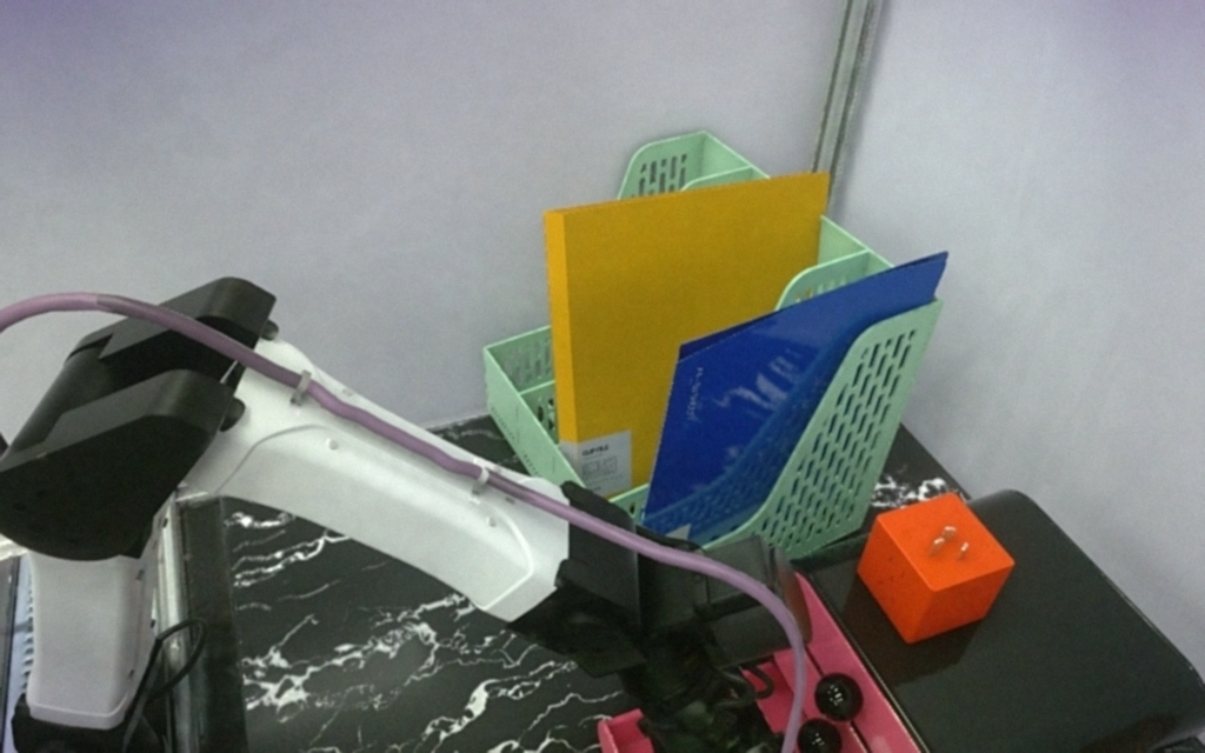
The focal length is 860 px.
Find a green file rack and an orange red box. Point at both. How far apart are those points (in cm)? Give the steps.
Green file rack: at (851, 501), depth: about 79.4 cm
Orange red box: at (899, 564), depth: about 52.6 cm
Difference across the image: about 4.8 cm
Depth difference = 79.4 - 52.6 = 26.8 cm
Total distance = sqrt(difference across the image^2 + depth difference^2) = sqrt(4.8^2 + 26.8^2) = 27.2 cm
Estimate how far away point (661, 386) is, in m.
0.78
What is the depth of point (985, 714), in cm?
50.5
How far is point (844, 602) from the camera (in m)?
0.56
